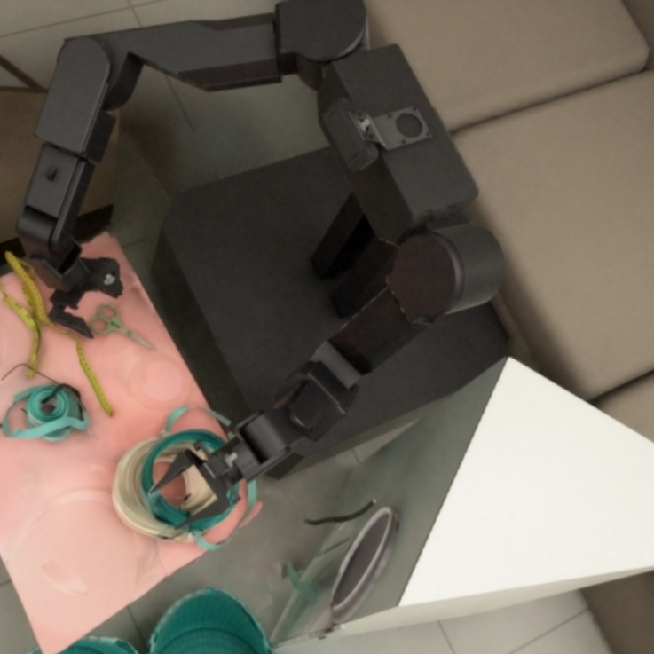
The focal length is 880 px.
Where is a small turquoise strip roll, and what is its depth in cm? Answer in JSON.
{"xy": [35, 418], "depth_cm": 149.2}
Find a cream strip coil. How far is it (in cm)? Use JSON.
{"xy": [130, 511], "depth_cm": 147.5}
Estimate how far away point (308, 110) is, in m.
2.238
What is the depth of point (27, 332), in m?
1.592
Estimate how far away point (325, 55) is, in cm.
126.4
